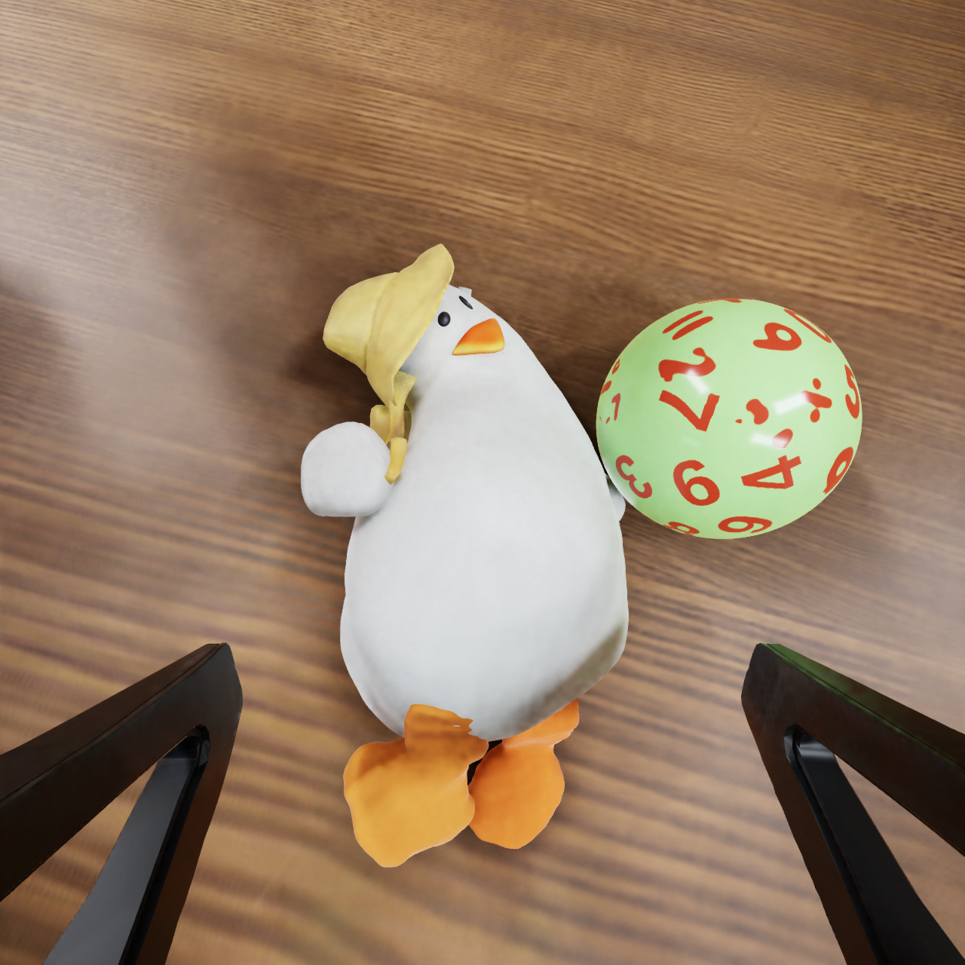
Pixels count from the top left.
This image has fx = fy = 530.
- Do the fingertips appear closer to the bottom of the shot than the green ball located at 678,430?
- Yes.
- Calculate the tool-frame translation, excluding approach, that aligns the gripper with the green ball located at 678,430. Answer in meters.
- 0.044m to the right and 0.030m up.
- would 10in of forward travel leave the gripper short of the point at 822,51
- No.
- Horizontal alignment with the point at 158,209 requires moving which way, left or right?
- Left.
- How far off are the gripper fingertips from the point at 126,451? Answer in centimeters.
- 15.8cm.
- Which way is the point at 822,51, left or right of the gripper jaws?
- Right.
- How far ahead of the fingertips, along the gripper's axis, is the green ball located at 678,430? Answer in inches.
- 1.8in.
